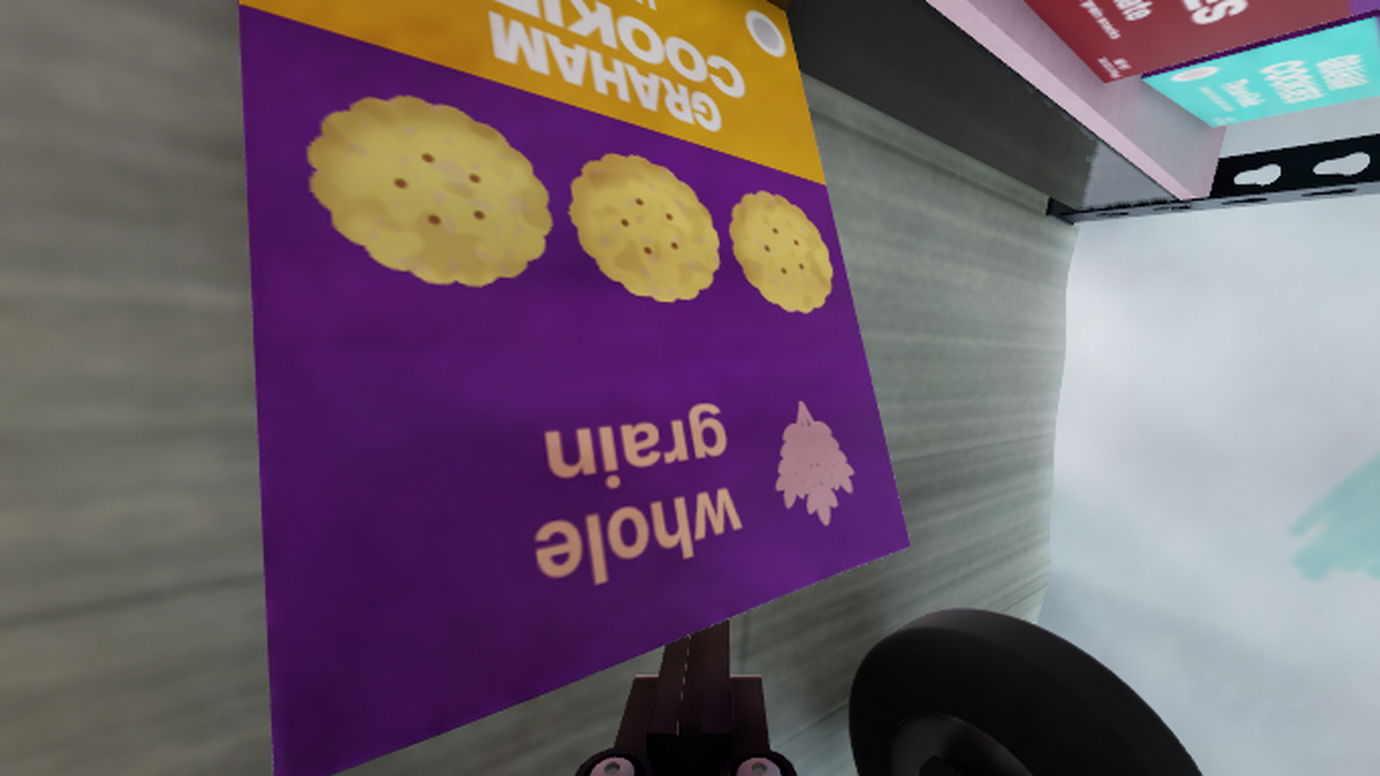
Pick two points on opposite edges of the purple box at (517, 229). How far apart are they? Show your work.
True span ≈ 13.4 cm
Edge pixels: (249, 242), (832, 215)
Span in the image = sqrt((832 - 249)^2 + (242 - 215)^2) = 584 px
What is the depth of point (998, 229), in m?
0.354
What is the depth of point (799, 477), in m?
0.122
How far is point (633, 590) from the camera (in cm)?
9.3
